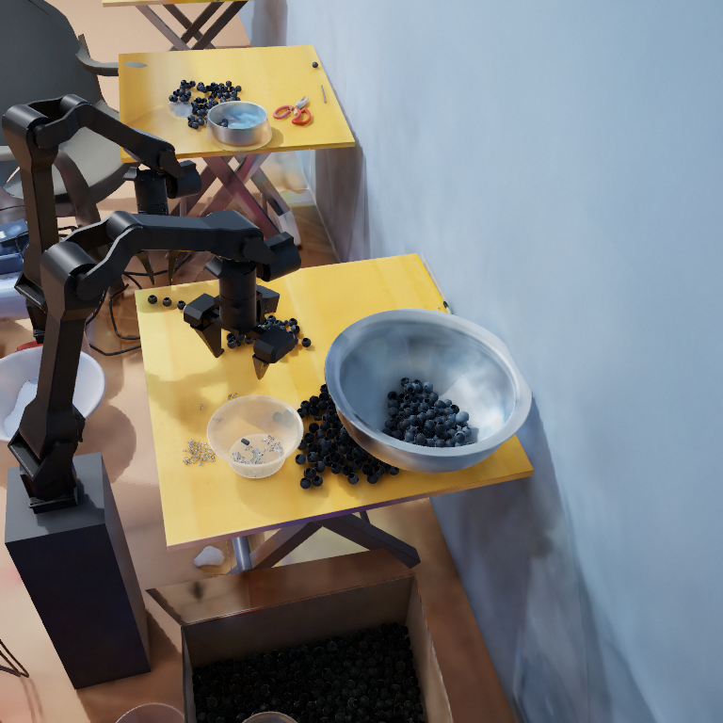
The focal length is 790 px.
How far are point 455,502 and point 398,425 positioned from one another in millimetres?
438

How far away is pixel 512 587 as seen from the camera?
1416 millimetres

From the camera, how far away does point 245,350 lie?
1442 mm

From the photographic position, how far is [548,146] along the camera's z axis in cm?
107.8

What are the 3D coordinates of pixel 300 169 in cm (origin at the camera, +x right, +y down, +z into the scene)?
(-21.9, -69.0, 284.9)

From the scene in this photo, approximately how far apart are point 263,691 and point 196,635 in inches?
6.20

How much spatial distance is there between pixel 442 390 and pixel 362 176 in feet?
2.938

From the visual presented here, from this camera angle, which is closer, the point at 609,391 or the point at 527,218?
the point at 609,391

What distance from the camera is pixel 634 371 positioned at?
0.946 meters

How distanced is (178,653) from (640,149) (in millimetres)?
1236

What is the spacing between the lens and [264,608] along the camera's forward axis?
139.0 cm

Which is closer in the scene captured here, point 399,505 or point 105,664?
point 105,664

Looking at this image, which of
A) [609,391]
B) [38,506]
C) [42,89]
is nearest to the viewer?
[609,391]

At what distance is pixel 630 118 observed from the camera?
2.896 feet

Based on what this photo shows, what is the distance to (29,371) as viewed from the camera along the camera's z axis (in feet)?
6.321

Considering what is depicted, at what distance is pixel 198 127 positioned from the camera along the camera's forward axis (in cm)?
201.6

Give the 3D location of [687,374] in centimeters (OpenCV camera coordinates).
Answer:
(34.9, 1.4, 84.7)
